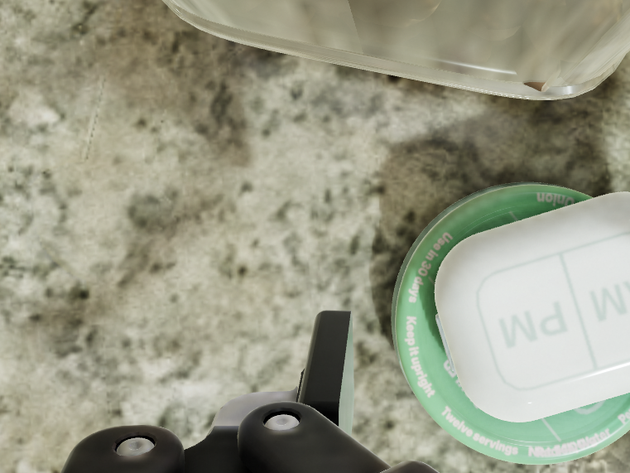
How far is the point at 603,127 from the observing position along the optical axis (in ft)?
0.699

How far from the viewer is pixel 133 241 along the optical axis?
0.752ft

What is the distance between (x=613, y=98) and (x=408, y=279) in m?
0.075

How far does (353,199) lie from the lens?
222mm

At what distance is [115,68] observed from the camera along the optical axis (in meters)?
0.230

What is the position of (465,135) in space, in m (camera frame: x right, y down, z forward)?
(0.041, -0.027, 0.218)

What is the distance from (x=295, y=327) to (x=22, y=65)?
0.345ft

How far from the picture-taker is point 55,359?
23.2 centimetres

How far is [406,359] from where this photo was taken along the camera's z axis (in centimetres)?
20.3

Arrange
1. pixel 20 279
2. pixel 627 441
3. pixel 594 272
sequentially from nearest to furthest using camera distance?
pixel 594 272
pixel 627 441
pixel 20 279

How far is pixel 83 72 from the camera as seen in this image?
23.1cm

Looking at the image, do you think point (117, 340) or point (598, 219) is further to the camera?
point (117, 340)

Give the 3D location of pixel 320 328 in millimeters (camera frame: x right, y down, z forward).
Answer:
(1, 16, 144)

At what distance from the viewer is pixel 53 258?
232 millimetres

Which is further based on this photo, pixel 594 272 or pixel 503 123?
pixel 503 123

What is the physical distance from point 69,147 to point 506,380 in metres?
0.134

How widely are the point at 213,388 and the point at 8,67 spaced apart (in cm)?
10.5
